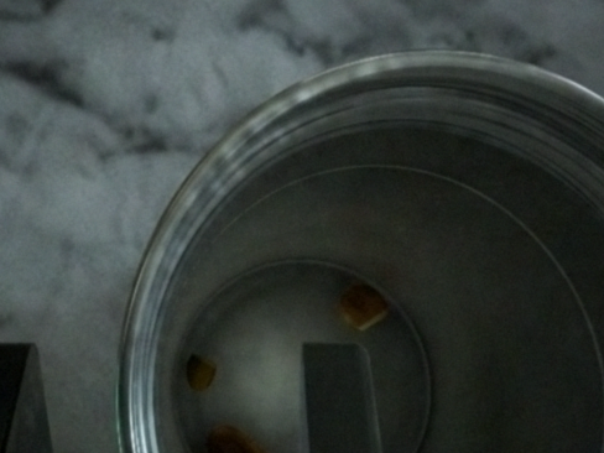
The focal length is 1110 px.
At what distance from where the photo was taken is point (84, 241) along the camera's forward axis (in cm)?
26.8

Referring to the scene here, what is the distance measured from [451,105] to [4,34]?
0.461 feet

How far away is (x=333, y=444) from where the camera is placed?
102 millimetres

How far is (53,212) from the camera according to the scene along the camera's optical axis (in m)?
0.268

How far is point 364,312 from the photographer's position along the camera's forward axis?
0.269 m

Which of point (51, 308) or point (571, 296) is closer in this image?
point (571, 296)

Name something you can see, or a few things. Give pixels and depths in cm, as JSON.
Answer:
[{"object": "small orange-brown chunk", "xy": [368, 312], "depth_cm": 26.9}]

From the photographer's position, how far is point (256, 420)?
26.6cm

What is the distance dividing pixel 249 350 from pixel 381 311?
0.034m

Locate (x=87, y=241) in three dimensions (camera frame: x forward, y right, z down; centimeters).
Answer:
(26.8, -5.2, 0.4)

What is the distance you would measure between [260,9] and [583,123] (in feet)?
0.435

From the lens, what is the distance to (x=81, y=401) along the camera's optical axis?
10.34 inches

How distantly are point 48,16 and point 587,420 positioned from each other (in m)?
0.160

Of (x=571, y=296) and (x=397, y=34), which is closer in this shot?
(x=571, y=296)

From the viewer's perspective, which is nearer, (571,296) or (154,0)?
(571,296)

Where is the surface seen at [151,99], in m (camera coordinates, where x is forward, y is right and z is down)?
(0.276, -0.038, -0.032)

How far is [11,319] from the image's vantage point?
0.861ft

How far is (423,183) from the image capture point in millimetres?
206
